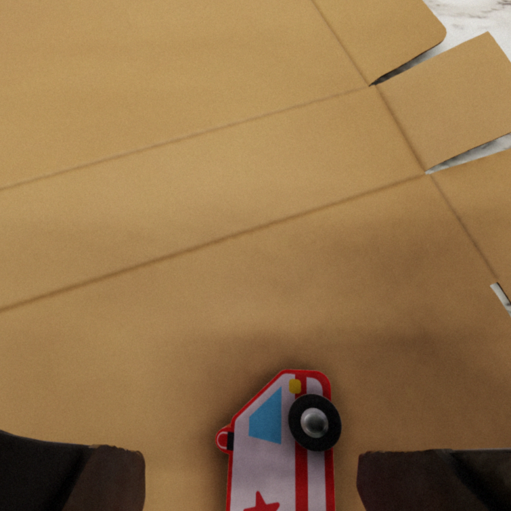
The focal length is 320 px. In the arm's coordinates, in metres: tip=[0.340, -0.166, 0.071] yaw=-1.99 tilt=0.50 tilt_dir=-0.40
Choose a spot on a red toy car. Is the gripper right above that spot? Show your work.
Red toy car: pixel (282, 434)
Where the gripper would land: (247, 430)
Error right in the picture ~ 0.011 m
Error up in the picture ~ 0.000 m
Picture right, in the arm's axes = (cos(yaw), sin(yaw)) = (cos(-1.99), sin(-1.99)) = (-0.407, -0.913)
Picture up, in the arm's axes = (-sin(yaw), cos(yaw)) = (0.913, -0.407)
Move = error right * picture right + error up * picture up = 0.011 * (-0.407, -0.913) + 0.000 * (0.913, -0.407) = (-0.004, -0.010) m
Target = tip + move = (0.340, -0.166) + (-0.004, -0.010) = (0.336, -0.176) m
Length of the move = sqrt((-0.004)**2 + (-0.010)**2) = 0.011 m
Lined up (within 0.02 m)? 0.011 < 0.02, so yes
